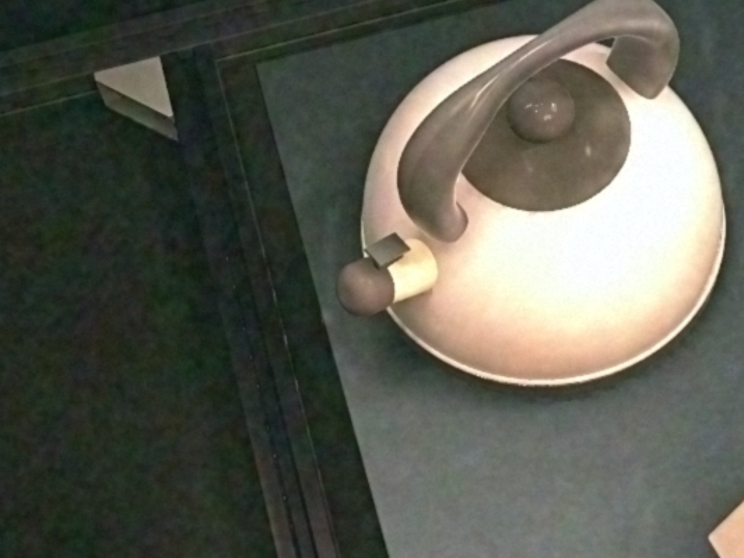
Input: Does a 9.8 centimetres opening suffice to grasp the white kettle at x=428, y=234 across its width? Yes or no?
Output: no
Input: How far is the white kettle at x=428, y=234 from me, looking through this camera? [centimeters] Number only.
Output: 59.7
